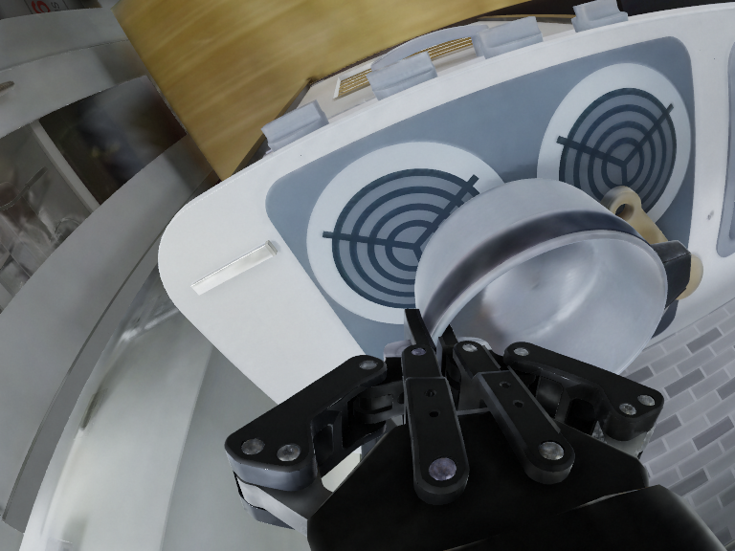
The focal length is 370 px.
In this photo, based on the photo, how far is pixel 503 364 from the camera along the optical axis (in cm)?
12.2

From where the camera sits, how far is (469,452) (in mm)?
79

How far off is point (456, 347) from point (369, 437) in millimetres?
43

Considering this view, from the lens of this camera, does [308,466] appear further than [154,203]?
No

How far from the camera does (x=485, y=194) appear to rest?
0.522ft

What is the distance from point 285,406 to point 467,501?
0.055 meters

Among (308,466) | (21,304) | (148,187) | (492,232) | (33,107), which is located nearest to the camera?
(308,466)

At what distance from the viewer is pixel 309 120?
0.673 ft

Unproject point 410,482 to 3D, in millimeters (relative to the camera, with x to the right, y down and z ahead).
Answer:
(9, 44, 70)

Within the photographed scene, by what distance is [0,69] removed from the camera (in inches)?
12.39

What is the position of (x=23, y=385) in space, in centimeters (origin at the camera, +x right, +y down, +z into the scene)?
(-39.5, 12.6, 28.6)

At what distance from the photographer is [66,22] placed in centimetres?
46.0

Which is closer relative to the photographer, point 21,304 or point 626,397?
point 626,397

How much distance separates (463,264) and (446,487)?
89mm

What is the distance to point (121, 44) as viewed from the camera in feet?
2.051

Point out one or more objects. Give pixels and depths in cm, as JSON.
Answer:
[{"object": "small silver bar", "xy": [234, 266], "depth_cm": 19.8}]

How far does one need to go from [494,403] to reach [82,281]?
55.1 cm

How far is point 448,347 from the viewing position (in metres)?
0.132
